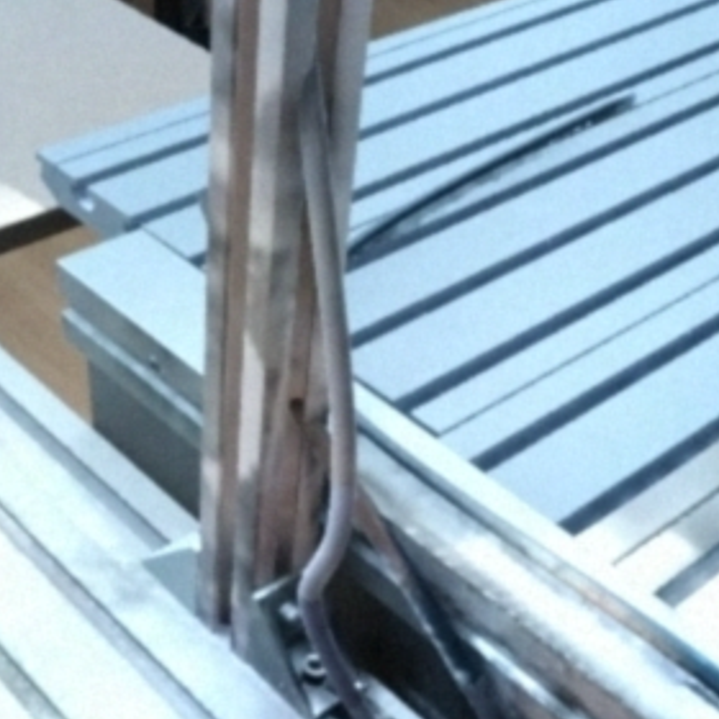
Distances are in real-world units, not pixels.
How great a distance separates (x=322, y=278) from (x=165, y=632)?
0.590ft

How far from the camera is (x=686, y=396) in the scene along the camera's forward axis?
497 mm

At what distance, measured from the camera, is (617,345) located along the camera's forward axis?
520mm

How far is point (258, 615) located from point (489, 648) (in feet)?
0.27

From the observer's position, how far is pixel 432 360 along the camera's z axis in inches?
19.84

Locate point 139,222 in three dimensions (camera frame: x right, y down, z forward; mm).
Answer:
(-95, -59, 584)

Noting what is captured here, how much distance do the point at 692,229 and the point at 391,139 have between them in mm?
146

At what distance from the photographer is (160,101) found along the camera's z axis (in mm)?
852

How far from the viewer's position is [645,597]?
0.41 m

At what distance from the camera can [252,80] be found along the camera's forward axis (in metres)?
0.36

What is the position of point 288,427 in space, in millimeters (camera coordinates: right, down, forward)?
(-23, 22, 430)

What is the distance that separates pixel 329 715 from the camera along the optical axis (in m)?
0.45

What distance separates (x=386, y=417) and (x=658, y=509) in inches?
3.86

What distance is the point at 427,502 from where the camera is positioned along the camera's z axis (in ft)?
1.43

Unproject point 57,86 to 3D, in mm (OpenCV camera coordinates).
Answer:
(-190, -171, 860)

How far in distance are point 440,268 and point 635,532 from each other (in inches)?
6.43

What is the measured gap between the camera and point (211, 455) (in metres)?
0.43
